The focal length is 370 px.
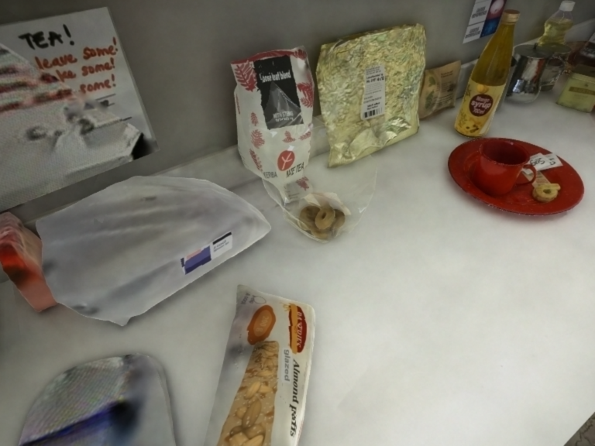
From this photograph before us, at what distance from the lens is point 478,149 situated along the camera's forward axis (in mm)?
849

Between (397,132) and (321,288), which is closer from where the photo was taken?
(321,288)

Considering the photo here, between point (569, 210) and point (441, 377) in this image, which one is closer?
point (441, 377)

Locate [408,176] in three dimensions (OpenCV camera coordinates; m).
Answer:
(0.243, -0.103, 0.811)

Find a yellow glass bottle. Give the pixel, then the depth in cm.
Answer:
[476,121], 87.4 cm

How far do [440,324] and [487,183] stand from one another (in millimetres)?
340

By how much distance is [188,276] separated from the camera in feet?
1.877

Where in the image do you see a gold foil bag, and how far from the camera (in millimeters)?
(381, 66), 788 millimeters

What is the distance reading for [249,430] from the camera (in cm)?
38.5

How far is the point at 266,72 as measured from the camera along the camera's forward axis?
0.585 m

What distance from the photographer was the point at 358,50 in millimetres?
755

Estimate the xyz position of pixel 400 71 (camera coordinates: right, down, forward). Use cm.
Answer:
(22.5, -33.2, 81.1)

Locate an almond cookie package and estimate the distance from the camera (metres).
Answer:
(283, 364), 0.437 metres

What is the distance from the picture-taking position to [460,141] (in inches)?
35.48

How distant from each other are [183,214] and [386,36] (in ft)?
1.794

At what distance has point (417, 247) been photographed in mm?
667

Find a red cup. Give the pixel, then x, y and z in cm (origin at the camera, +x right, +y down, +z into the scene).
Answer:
[492, 168], at (37.8, -10.6, 72.0)

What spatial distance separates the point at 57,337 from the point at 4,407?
0.102m

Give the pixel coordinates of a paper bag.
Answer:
[285,72]

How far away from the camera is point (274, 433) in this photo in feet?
1.254

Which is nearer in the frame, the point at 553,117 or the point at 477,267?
the point at 477,267

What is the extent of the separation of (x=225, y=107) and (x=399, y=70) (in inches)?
15.59
